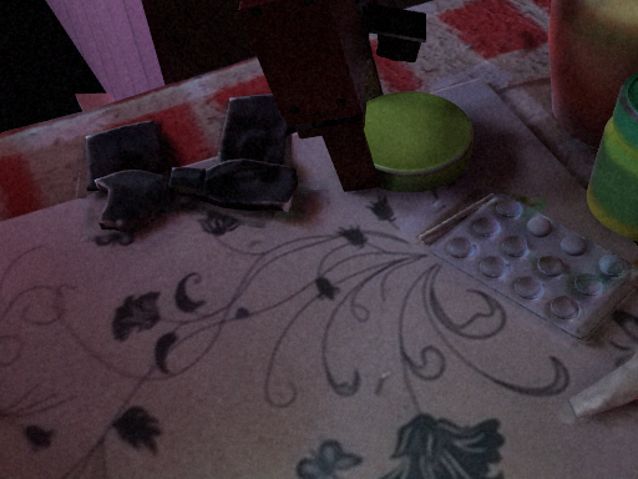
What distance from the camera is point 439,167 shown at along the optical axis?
1.464ft

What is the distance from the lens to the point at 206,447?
1.154 ft

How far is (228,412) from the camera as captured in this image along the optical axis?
36.3cm

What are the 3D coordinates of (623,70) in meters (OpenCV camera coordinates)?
(0.174, -0.096, 0.410)

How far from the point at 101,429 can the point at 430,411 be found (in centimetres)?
16.5

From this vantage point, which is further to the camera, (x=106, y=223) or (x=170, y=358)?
(x=106, y=223)

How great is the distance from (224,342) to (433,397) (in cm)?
11.5

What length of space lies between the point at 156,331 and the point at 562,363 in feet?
0.71

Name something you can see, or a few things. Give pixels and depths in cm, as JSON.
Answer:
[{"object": "bow", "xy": [248, 180], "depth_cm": 45.6}, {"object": "thin stick", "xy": [435, 228], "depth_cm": 42.9}]

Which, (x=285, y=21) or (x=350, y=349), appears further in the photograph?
(x=350, y=349)

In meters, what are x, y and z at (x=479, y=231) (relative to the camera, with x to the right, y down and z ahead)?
(0.094, -0.005, 0.425)

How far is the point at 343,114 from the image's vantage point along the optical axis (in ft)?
1.24

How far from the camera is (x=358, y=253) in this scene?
1.397 feet

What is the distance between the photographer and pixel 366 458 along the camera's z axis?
1.123ft

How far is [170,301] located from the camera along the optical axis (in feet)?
1.35

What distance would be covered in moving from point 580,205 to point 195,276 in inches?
9.31

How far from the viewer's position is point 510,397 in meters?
0.36

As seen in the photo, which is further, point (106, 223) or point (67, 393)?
point (106, 223)
